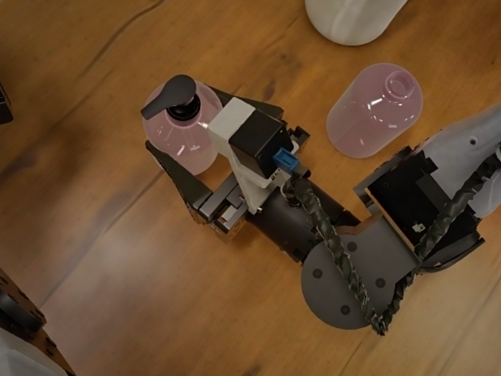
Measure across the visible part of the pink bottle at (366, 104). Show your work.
True size ≈ 6.1 cm
Opposite edges: (348, 86), (398, 135)
Apparent size = √((398 - 348)² + (135 - 86)²) = 70 px
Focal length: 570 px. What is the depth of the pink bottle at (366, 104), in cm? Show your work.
Depth = focal length · true size / apparent size = 570 · 6.1 / 70 = 49.7 cm
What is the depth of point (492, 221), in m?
0.581
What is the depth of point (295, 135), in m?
0.455
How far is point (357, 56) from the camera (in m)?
0.615
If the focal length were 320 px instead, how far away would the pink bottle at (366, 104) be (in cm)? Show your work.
Depth = focal length · true size / apparent size = 320 · 6.1 / 70 = 27.9 cm
